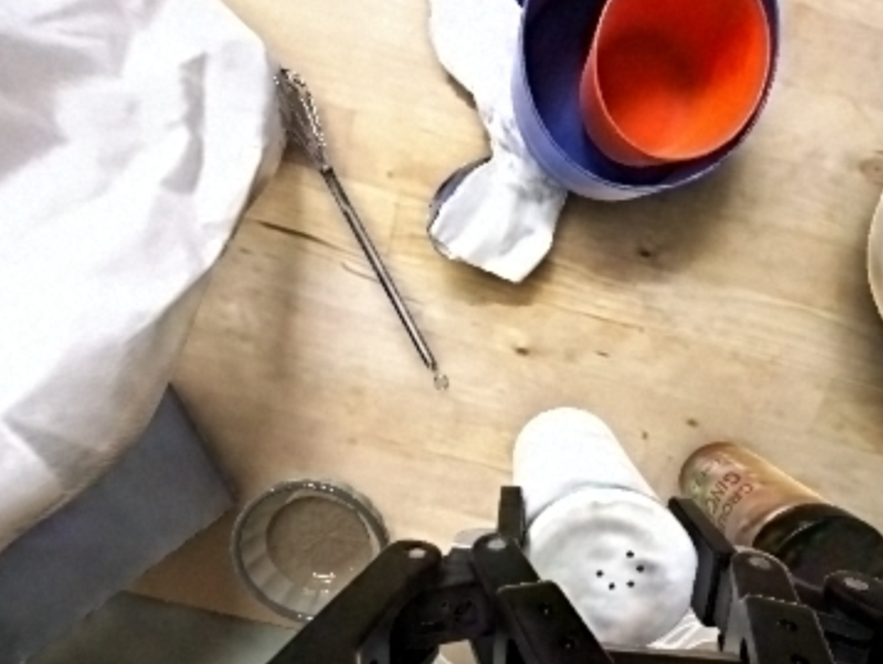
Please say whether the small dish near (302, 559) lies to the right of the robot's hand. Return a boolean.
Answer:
False
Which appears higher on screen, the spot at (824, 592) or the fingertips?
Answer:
The fingertips.
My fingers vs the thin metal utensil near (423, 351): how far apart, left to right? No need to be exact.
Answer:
Left: 3 inches.
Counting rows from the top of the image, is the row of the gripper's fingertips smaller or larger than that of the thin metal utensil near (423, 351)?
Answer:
Larger.
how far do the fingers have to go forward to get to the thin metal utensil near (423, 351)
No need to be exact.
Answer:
4 inches.
